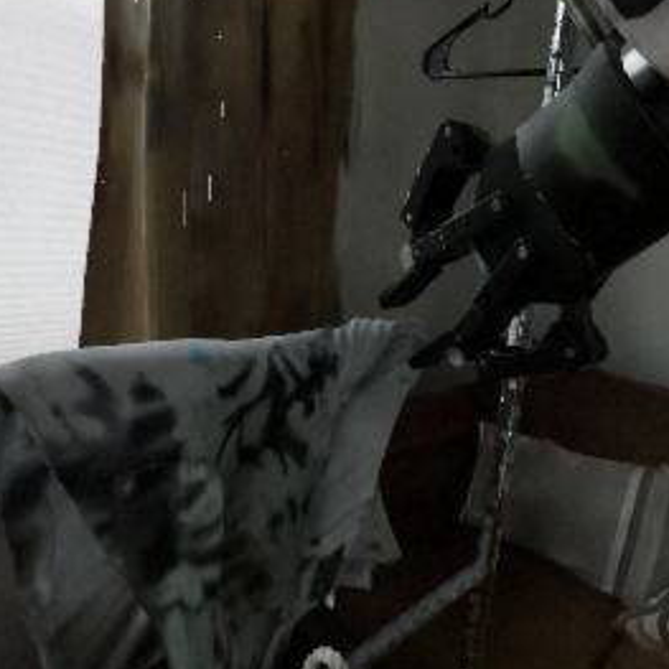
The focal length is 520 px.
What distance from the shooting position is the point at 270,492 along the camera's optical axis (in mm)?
253

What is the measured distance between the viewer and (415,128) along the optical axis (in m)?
1.633

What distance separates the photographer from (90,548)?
239 millimetres

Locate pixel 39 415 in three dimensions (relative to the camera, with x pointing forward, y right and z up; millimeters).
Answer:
(188, -77, -23)

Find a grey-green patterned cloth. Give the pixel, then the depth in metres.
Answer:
(166, 441), 0.198 metres

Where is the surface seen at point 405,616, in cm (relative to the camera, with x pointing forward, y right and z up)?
(50.5, 9.1, -27.1)

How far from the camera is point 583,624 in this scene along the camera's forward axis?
970 mm

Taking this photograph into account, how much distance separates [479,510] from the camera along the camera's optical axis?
4.340ft

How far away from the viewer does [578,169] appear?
0.164m

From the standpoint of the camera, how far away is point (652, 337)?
147.6cm

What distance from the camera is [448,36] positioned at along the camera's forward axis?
590 mm
